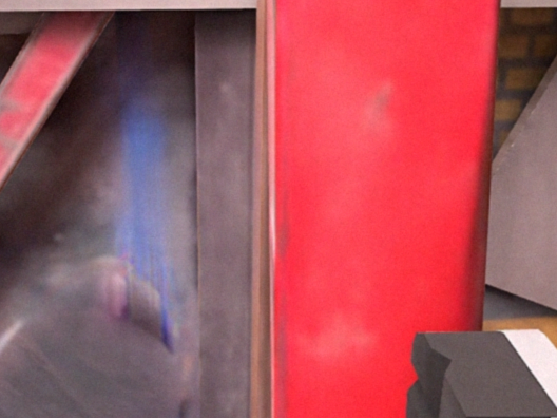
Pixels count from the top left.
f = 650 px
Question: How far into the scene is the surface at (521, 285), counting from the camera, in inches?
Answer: Approximately 17.3 inches.

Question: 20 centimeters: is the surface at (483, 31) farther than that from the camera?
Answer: No.

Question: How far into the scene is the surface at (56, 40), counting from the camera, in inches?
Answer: Approximately 12.5 inches.

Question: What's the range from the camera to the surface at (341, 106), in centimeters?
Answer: Approximately 10.6 centimeters.

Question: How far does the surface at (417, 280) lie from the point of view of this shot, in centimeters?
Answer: Approximately 11.5 centimeters.

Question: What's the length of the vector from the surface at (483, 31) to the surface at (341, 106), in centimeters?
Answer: Approximately 2.6 centimeters.

